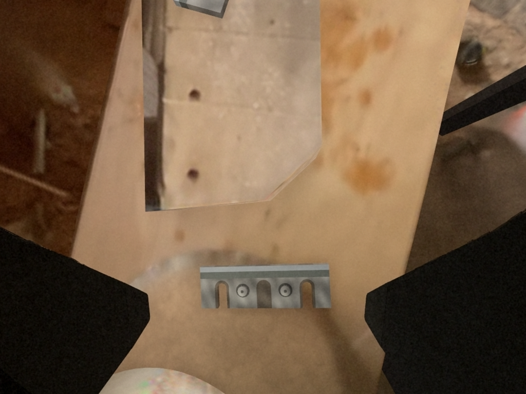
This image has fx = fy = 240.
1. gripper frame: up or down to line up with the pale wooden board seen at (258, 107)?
Up
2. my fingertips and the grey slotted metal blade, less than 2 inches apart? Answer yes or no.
No
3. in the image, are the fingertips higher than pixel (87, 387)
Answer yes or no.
Yes
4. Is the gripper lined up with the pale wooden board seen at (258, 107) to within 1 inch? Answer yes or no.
No
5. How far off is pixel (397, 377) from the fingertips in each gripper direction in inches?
Right 7.6 inches, then down 10.1 inches, then forward 8.2 inches
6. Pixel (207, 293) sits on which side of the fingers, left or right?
Left
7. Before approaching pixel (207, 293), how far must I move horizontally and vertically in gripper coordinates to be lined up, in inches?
Left 1.4 inches, then down 1.5 inches
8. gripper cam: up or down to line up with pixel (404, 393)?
Down
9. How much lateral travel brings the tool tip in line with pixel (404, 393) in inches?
Right 7.4 inches
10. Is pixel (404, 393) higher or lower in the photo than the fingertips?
Lower
